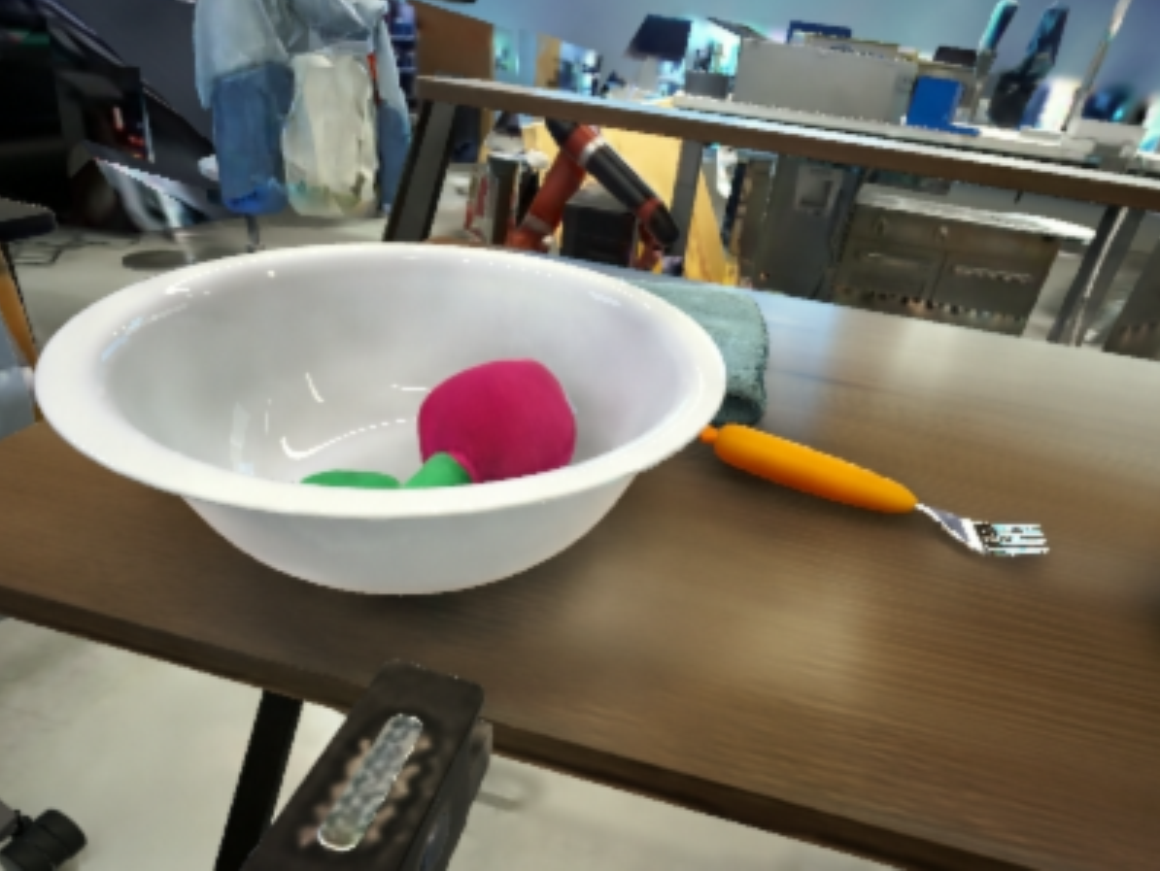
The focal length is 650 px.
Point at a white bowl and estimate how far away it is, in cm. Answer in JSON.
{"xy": [249, 368], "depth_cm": 25.9}
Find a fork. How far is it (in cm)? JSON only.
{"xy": [864, 490], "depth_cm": 27.7}
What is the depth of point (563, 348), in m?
0.303
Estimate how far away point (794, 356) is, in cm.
43.5
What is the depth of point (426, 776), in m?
0.085
